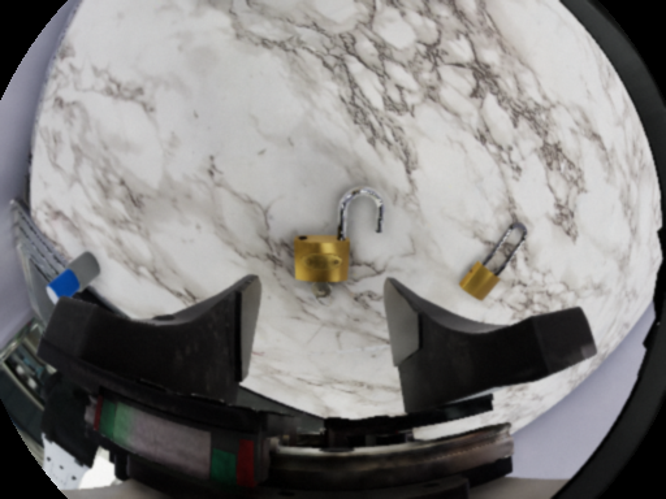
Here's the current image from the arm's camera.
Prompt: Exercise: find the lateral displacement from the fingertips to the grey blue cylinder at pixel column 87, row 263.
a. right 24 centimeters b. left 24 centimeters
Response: b

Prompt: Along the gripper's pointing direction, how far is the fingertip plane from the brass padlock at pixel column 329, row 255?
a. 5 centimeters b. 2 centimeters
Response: b

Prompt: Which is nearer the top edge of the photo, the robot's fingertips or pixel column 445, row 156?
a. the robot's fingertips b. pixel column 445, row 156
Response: b

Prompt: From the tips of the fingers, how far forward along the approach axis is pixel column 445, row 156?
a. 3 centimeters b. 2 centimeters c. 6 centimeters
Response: c

